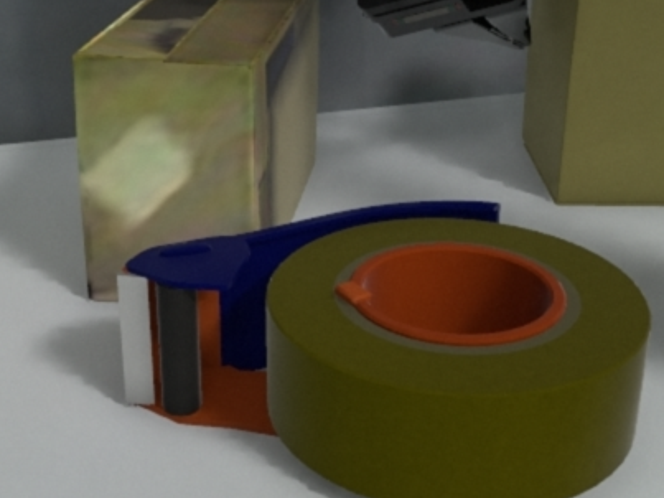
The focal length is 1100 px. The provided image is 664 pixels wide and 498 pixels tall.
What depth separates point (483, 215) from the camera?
1.423 ft

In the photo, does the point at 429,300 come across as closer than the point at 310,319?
No

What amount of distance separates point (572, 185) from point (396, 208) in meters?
0.18

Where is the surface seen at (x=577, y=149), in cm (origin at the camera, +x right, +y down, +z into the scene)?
(12.7, -5.1, 56.6)

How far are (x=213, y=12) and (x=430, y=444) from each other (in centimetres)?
25.1

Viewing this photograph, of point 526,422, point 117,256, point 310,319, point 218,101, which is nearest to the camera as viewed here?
point 526,422

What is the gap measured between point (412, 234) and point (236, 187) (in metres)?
0.08

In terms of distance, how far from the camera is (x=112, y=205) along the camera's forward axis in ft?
1.49

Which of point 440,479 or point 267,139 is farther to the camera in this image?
point 267,139

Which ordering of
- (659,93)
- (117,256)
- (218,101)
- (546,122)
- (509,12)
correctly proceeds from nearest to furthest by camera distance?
(218,101)
(117,256)
(509,12)
(659,93)
(546,122)

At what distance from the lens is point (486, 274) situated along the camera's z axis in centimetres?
40.4

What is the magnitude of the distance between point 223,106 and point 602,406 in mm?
190

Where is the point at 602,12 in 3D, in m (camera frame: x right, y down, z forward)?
(0.132, -0.116, 0.535)

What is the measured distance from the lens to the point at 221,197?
0.45 m

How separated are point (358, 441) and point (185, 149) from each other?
0.522 ft

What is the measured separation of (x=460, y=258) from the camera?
40.5cm

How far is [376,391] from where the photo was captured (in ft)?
1.06

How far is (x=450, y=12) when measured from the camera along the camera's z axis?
1.686ft

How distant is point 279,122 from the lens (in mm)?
490

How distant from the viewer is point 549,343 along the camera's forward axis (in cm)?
34.4

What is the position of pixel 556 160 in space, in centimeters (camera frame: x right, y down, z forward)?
(11.8, -4.7, 57.9)

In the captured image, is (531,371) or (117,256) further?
(117,256)

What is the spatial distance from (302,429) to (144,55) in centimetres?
17.1
